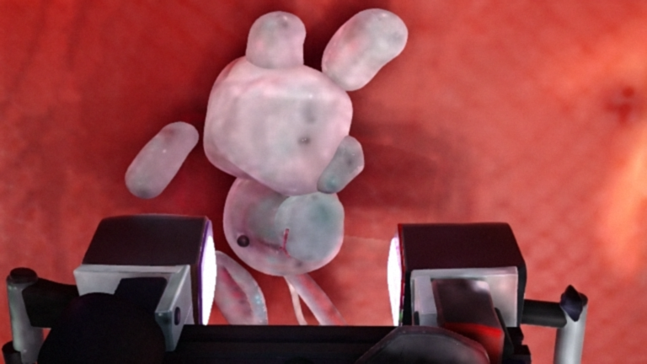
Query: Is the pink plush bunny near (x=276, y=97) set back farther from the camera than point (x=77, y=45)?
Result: no
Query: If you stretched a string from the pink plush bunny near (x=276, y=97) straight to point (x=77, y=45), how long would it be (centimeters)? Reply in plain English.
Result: From the pink plush bunny near (x=276, y=97) to point (x=77, y=45) it is 6.7 cm.
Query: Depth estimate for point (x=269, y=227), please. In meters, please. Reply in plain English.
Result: Point (x=269, y=227) appears at a camera distance of 0.196 m.
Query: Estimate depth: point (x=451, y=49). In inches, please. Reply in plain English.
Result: Point (x=451, y=49) lies at roughly 8.3 in from the camera.
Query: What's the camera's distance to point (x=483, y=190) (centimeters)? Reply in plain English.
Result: Point (x=483, y=190) lies at roughly 22.8 cm from the camera.
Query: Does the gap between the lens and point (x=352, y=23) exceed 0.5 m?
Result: no
